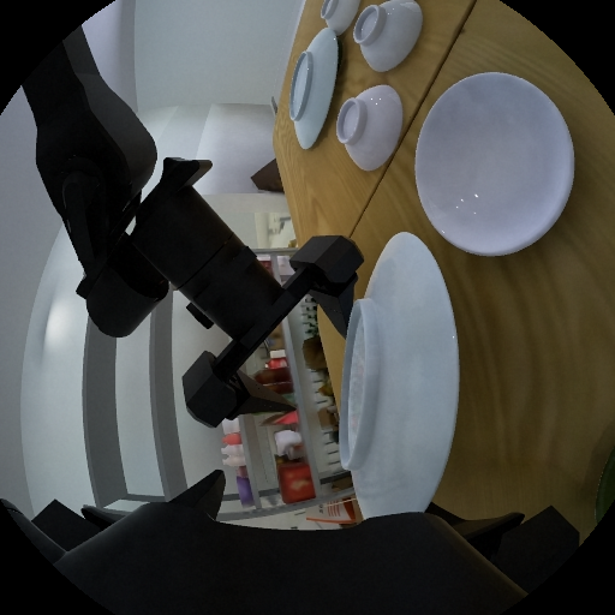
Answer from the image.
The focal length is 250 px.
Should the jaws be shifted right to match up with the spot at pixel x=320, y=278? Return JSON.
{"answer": true}

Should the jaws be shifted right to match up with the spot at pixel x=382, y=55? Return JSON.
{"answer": true}

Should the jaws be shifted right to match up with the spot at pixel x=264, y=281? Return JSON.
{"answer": false}

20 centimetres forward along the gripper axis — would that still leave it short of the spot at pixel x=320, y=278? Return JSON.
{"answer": false}

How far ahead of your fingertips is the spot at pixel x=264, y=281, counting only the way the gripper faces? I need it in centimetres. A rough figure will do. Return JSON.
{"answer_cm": 7}

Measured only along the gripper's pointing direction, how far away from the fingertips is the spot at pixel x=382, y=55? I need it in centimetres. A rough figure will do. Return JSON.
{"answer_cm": 5}

